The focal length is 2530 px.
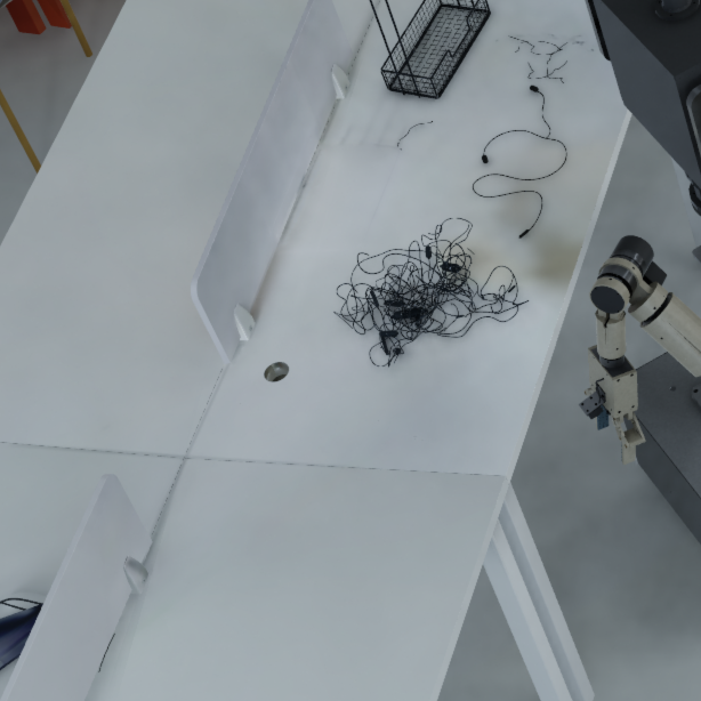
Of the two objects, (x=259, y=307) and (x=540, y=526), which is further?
(x=540, y=526)

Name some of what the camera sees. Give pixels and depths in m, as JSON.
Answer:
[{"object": "white desk divider panel", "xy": [300, 114], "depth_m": 4.801}, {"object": "black wire rack", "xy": [477, 32], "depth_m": 4.966}]

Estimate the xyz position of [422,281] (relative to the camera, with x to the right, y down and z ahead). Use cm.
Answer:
(12.8, -12.2, 448.1)

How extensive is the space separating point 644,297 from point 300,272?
3.535 feet

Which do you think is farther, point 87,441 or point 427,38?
point 427,38

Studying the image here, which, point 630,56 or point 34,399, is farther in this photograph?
point 34,399

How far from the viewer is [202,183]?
4.916 meters

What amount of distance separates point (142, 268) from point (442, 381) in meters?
0.725

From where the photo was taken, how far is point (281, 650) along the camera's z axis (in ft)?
13.444

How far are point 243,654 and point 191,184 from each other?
115.8 centimetres

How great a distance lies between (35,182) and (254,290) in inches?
26.26

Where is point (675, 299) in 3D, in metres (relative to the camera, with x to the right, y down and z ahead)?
(0.478, -0.075, 3.727)

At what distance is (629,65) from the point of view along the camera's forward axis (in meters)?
4.135

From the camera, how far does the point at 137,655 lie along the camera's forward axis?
13.706ft

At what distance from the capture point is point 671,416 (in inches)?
188.24

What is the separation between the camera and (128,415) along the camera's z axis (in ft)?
14.943

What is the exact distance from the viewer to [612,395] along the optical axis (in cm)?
378.9

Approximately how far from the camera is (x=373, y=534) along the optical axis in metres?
4.202
